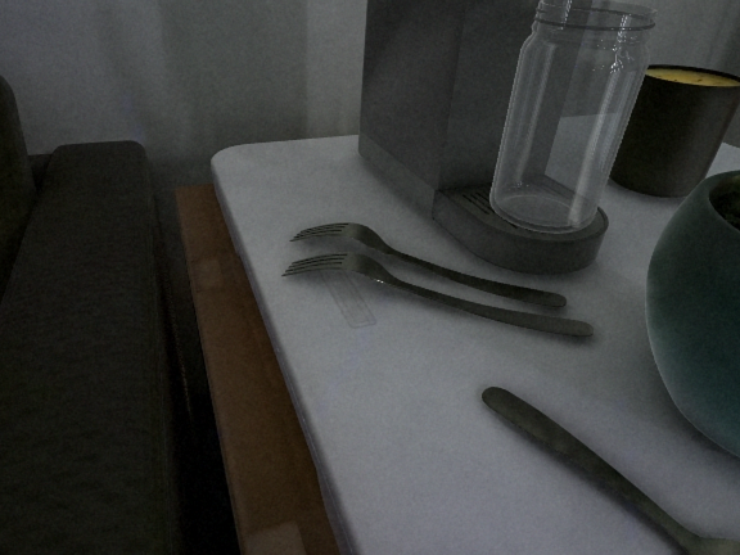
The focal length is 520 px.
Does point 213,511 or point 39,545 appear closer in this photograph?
point 39,545

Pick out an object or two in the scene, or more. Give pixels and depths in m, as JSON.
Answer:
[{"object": "silver spoon", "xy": [571, 446], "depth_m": 0.239}, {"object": "clear glass jar", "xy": [572, 71], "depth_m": 0.306}, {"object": "silver fork", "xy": [361, 230], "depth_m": 0.375}]

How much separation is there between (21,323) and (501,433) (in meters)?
0.34

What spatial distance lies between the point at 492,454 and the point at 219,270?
0.885 feet

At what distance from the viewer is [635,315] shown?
342mm

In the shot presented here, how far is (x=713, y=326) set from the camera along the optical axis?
215 millimetres

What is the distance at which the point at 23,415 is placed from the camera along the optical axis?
0.970ft

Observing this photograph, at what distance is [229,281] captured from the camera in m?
0.41

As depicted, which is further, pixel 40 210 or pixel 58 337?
pixel 40 210

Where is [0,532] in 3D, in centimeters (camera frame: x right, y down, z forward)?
(-17.6, 12.2, 23.8)

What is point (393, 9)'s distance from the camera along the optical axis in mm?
428

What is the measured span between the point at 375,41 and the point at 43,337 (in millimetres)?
363

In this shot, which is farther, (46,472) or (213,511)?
(213,511)

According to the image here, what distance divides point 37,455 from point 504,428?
0.814ft

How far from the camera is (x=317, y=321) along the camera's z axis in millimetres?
315

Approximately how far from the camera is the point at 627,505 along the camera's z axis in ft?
0.74

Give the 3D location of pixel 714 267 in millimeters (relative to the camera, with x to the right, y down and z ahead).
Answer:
(136, -4, 214)

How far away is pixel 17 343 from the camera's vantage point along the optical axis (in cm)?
34.6
